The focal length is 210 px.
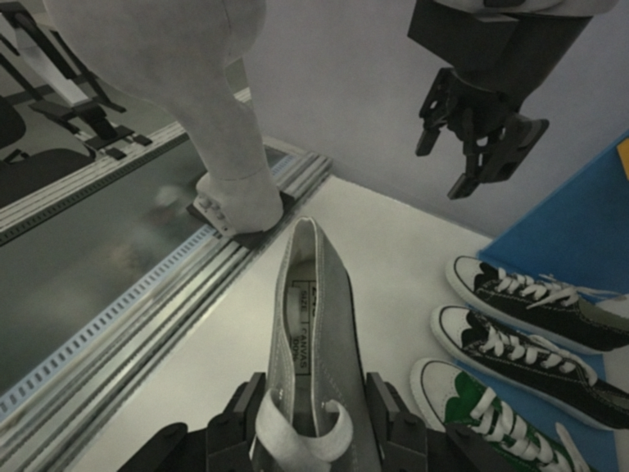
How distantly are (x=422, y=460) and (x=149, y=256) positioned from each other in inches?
21.98

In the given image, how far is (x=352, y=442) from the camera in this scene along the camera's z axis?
10.5 centimetres

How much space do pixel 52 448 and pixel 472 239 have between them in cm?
80.8

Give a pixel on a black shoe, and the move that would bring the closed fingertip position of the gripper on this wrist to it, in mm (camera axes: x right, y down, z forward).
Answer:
[563, 319], offset (391, 36, 201)

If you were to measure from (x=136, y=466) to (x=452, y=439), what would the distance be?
0.366 ft

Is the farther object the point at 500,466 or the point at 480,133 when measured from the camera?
the point at 480,133

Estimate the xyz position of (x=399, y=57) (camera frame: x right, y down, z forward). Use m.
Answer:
(0.164, -0.345, 0.409)

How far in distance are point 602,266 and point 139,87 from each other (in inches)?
26.85

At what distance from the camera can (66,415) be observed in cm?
31.0

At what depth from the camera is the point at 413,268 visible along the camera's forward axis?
1.479 feet

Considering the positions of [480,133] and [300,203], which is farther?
[300,203]

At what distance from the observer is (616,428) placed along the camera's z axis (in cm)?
27.3

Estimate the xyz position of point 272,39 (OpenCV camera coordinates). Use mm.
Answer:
(-103, -478, 514)

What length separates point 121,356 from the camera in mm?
353

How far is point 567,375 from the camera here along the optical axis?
0.274 m

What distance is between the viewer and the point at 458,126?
0.237 m

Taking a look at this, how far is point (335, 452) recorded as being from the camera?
0.082 metres

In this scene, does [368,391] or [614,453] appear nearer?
[368,391]
